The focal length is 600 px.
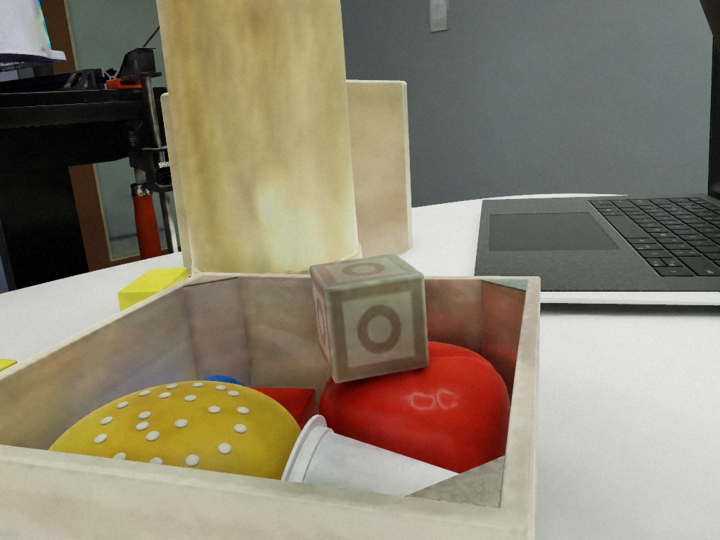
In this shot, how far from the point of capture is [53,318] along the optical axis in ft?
1.32

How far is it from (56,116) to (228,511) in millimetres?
504

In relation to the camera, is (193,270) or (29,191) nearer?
(193,270)

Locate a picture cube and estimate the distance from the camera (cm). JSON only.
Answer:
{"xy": [351, 326], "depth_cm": 17.0}

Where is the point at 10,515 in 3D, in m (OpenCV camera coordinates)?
(-0.067, 0.047, 0.116)

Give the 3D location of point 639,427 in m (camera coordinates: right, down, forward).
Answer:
(0.105, 0.059, 0.227)

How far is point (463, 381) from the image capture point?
6.82 inches

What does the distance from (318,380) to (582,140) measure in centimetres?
178.9

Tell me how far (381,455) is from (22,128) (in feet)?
1.84

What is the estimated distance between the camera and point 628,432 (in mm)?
224

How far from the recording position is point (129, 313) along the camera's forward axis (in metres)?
0.19

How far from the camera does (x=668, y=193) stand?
5.548ft

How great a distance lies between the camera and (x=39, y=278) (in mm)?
597

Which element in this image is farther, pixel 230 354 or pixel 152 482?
pixel 230 354

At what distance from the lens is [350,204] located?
0.31 m

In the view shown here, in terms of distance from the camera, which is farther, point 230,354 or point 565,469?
point 230,354

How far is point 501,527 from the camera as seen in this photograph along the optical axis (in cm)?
8.6

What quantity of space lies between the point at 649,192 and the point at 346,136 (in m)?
1.65
